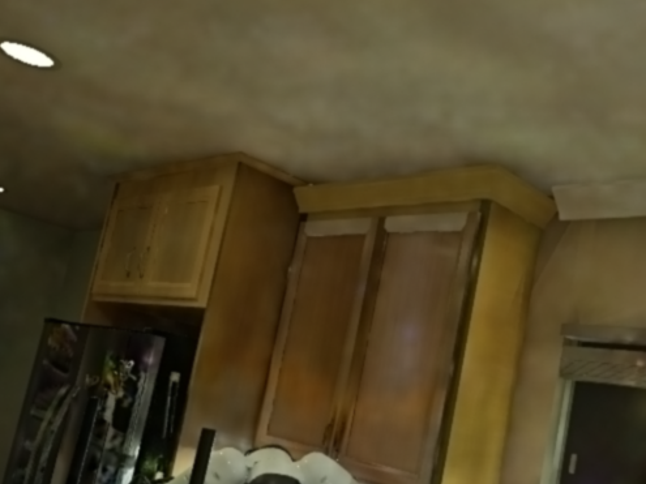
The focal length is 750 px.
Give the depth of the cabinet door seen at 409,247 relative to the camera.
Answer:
8.0 feet
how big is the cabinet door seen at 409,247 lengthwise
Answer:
2.8 feet
